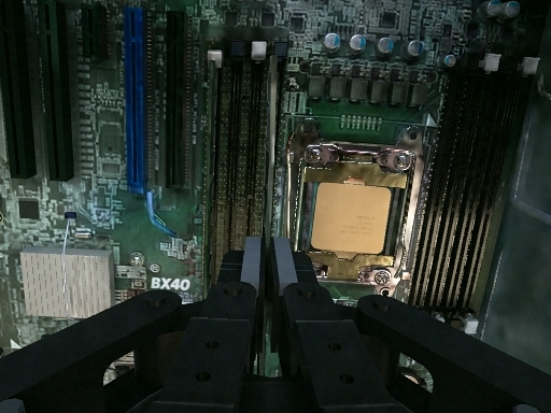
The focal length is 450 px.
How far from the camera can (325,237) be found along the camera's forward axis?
259mm

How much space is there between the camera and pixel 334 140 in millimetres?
247

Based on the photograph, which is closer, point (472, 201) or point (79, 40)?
point (79, 40)

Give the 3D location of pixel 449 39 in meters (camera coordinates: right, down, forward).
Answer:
(0.091, -0.088, 0.236)

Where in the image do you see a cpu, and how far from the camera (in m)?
(348, 229), 0.258 m

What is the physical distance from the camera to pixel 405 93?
23.7 centimetres

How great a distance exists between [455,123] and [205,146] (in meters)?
0.137

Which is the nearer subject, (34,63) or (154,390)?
(154,390)

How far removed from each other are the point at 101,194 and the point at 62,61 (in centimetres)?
7.2

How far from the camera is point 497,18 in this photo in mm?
234

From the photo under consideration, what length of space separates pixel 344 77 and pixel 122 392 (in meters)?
0.190

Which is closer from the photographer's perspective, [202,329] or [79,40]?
[202,329]

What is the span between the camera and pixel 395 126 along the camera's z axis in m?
0.249

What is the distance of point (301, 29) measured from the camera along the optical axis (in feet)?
0.762

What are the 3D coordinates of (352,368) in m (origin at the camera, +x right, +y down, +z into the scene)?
(0.013, 0.028, 0.078)

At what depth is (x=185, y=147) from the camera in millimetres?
247

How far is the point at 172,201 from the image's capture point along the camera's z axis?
0.842 feet

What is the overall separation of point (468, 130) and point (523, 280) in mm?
86
